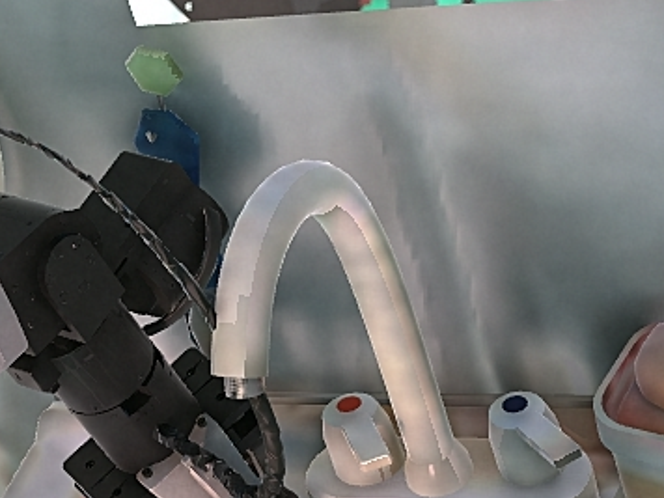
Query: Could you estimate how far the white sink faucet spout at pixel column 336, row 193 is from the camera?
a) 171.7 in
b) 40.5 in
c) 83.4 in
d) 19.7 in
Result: b) 40.5 in
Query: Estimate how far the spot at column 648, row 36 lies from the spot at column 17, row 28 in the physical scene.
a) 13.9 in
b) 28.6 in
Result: a) 13.9 in
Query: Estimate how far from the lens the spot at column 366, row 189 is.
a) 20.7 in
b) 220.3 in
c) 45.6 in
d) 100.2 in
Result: c) 45.6 in
